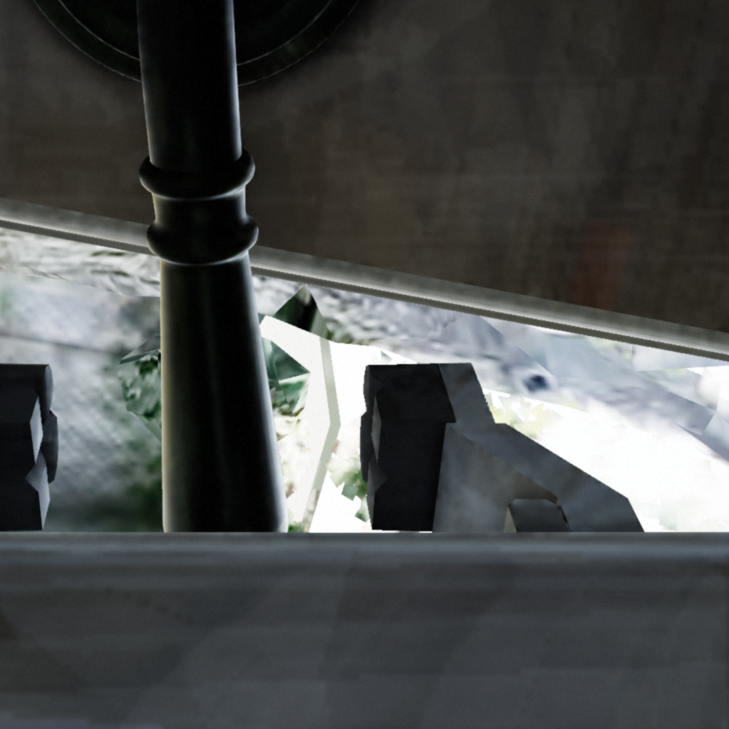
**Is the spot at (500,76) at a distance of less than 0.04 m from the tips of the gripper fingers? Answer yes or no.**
no

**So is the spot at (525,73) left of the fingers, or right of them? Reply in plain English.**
The spot at (525,73) lies to the gripper's right.

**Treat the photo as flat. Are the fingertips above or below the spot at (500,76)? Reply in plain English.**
In the photo, the fingertips are below the spot at (500,76).

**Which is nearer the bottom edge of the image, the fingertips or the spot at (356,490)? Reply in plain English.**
The spot at (356,490) is closer to the bottom edge than the fingertips.

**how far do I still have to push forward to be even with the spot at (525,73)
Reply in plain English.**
Ignoring sideways offset, the spot at (525,73) is ahead of the fingertips along the approach axis by 0.068 m.

